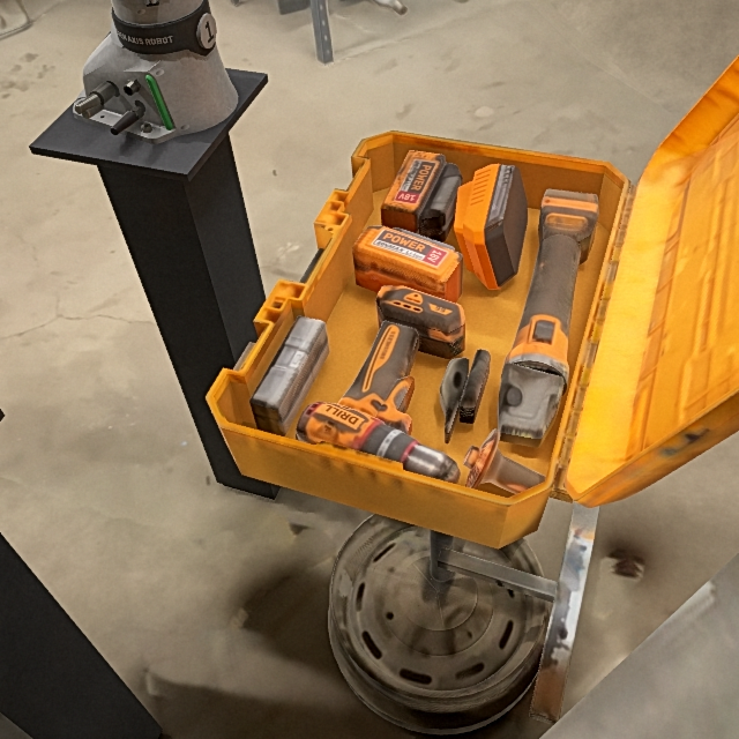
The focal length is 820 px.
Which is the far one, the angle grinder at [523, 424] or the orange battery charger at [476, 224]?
orange battery charger
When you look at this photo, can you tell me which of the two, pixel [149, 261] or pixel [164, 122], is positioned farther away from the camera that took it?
pixel [149, 261]
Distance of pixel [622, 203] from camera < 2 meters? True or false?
true
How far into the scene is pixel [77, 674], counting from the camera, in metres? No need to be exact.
1.12
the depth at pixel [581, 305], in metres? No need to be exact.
0.94
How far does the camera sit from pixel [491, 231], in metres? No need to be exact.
0.90
